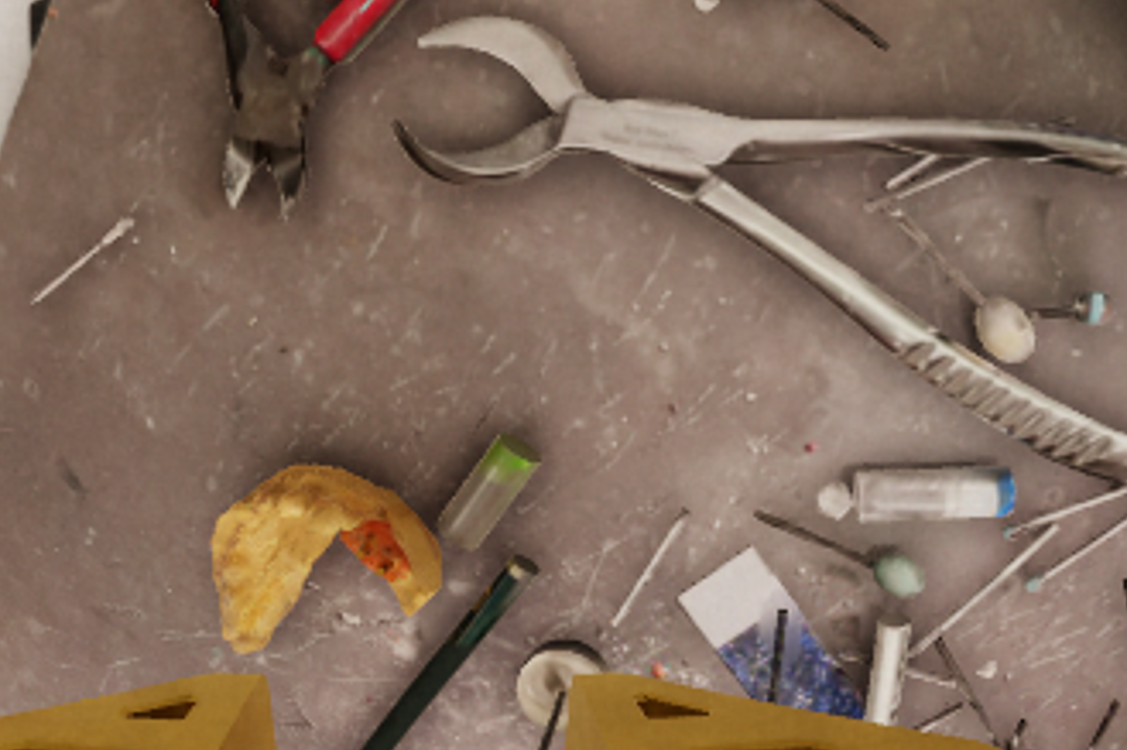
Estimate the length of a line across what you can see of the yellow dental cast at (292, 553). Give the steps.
Real size ≈ 5.1 cm
Endpoints: (212, 572), (423, 524)
Size in pixels = √((423 − 212)² + (572 − 524)²) = 216 px
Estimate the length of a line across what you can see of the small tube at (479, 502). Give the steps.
Real size ≈ 2.8 cm
Endpoints: (451, 540), (525, 442)
Size in pixels = √((525 − 451)² + (540 − 442)²) = 123 px
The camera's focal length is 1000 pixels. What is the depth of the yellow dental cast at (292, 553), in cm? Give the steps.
Depth = focal length × real size / size in pixels = 1000 × 5.1 / 216 = 23.6 cm
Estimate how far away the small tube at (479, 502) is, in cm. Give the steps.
Depth = focal length × real size / size in pixels = 1000 × 2.8 / 123 = 22.8 cm
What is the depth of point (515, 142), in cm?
20.8
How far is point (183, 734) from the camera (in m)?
0.062
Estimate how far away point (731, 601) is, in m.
0.223
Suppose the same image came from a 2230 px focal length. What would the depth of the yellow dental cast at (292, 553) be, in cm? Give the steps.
Depth = focal length × real size / size in pixels = 2230 × 5.1 / 216 = 52.7 cm
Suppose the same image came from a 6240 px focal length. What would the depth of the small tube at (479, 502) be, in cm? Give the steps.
Depth = focal length × real size / size in pixels = 6240 × 2.8 / 123 = 142.0 cm
